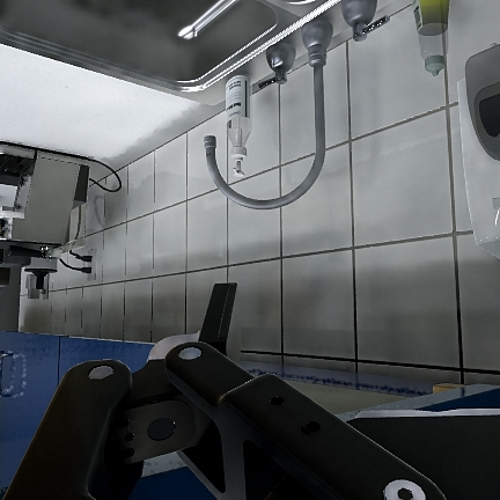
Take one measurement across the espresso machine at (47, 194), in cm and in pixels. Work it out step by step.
True size ≈ 30.1 cm
Edges: (45, 246), (50, 150)
Size in pixels = √((50 − 45)² + (246 − 150)²) = 96 px
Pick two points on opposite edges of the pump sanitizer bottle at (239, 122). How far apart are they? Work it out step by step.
True size ≈ 22.2 cm
Edges: (239, 74), (239, 177)
Size in pixels = 177 − 74 = 103 px
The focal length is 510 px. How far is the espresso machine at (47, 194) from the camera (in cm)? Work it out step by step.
Depth = focal length × true size / size in pixels = 510 × 30.1 / 96 = 159.9 cm
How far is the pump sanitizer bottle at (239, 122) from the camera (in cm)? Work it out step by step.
Depth = focal length × true size / size in pixels = 510 × 22.2 / 103 = 109.9 cm
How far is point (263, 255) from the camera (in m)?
1.133
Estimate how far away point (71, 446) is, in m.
0.086
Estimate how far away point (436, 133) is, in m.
0.808
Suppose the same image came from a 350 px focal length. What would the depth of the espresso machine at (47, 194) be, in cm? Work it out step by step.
Depth = focal length × true size / size in pixels = 350 × 30.1 / 96 = 109.7 cm
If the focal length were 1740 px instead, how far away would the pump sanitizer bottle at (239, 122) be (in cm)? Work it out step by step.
Depth = focal length × true size / size in pixels = 1740 × 22.2 / 103 = 375.0 cm
